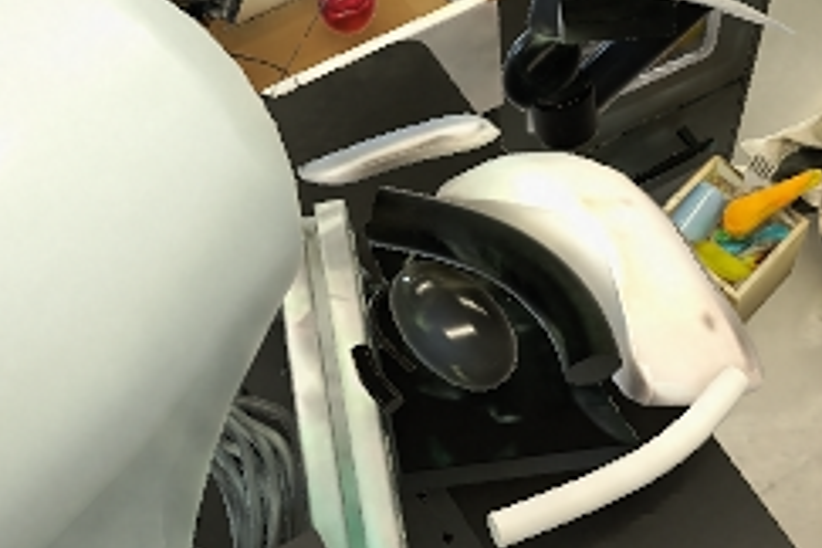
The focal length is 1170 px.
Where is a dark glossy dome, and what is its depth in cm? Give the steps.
Pixel: (448, 309)
Edges: (399, 271), (507, 378)
Size in pixels = √((507 − 399)² + (378 − 271)²) = 152 px
Physical size ≈ 7.8 cm
Distance from the camera = focal length × physical size ÷ size in pixels = 1170 × 7.8 ÷ 152 = 60.0 cm
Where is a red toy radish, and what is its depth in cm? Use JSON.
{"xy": [343, 8], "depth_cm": 100.6}
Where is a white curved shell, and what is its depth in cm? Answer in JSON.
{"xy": [634, 275], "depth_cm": 56.9}
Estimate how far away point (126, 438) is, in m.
0.204
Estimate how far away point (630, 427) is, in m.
0.606
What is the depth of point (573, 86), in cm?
63.0
